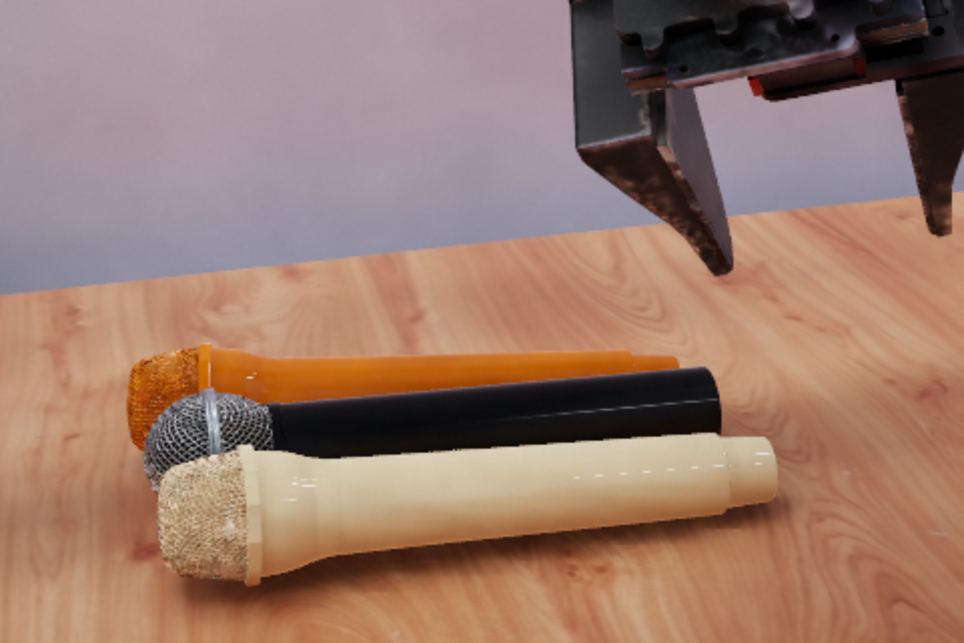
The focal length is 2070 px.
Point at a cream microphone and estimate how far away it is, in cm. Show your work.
Pixel: (429, 499)
Edges: (158, 528), (762, 436)
Size in the image = √((762 − 158)² + (528 − 436)²) = 611 px
Real size ≈ 23.4 cm
Distance = focal length × real size / size in the image = 2070 × 23.4 / 611 = 79.3 cm
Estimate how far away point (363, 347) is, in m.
1.011
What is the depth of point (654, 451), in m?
0.793
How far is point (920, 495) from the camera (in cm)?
82.0
